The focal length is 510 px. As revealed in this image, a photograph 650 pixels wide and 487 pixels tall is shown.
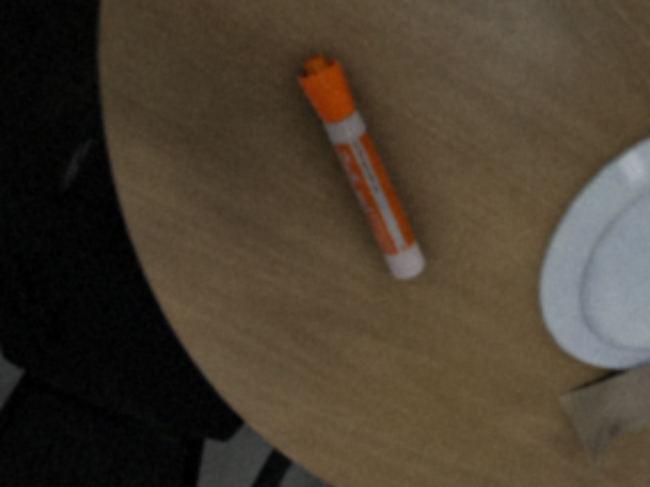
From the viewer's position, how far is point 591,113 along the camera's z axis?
21.6cm

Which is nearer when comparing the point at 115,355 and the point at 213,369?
the point at 213,369

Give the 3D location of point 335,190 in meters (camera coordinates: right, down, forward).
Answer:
(0.005, -0.026, 0.253)

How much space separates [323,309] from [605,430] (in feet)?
0.862

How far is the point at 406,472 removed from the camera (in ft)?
1.330

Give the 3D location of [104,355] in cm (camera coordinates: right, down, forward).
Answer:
(-35.6, 17.4, 74.7)

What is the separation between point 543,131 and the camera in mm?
225

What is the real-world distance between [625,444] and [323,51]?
41.0 centimetres

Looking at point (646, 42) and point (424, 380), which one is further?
point (424, 380)

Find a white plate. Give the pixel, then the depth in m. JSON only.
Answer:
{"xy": [632, 273], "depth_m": 0.254}

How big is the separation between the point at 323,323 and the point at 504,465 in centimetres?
23.1

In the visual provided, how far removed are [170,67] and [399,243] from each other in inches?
5.47

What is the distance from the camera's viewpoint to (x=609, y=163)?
0.747 ft

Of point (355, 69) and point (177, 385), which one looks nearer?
point (355, 69)

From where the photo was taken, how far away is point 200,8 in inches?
8.02

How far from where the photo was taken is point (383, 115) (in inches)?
9.00

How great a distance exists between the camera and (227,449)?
1.258m

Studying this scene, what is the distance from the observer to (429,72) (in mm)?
215

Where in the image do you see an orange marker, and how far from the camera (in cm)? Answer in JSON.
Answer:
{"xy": [401, 259], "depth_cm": 25.2}
